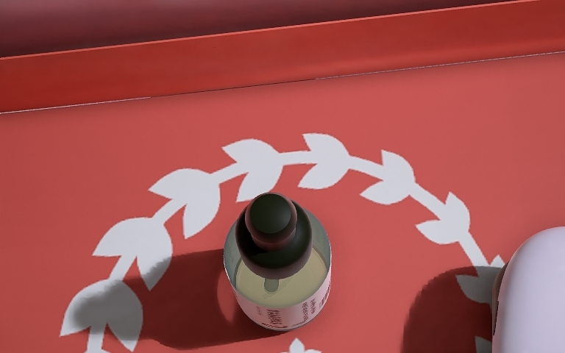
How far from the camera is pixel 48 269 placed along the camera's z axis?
355 mm

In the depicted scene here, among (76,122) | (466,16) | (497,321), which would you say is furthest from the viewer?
(76,122)

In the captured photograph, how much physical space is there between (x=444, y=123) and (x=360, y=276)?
5.3cm

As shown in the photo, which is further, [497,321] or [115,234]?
[115,234]

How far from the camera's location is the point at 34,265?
0.36 m

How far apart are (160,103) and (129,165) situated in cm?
2.2

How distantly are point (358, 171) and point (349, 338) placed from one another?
50mm

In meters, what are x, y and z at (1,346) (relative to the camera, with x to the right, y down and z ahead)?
(-0.081, 0.049, 0.349)

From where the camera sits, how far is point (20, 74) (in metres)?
0.35

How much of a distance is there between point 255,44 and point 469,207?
7.8 cm

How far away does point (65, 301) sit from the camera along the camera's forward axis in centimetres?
35.2

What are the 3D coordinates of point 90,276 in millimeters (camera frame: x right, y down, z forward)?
(-56, 29, 354)

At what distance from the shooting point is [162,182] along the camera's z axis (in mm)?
361

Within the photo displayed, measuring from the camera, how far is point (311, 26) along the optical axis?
0.34 meters

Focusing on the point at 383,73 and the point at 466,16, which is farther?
the point at 383,73

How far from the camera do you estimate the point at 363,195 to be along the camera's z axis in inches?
14.08

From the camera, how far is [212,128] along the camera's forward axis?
0.36 metres

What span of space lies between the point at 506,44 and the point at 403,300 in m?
0.08

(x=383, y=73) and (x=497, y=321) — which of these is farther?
(x=383, y=73)

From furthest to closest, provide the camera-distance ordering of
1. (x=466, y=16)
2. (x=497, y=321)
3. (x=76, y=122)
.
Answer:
(x=76, y=122) → (x=466, y=16) → (x=497, y=321)

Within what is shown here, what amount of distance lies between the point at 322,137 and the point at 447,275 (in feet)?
0.18

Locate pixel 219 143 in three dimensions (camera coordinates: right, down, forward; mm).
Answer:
(-19, -10, 364)

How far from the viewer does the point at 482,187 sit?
0.36m
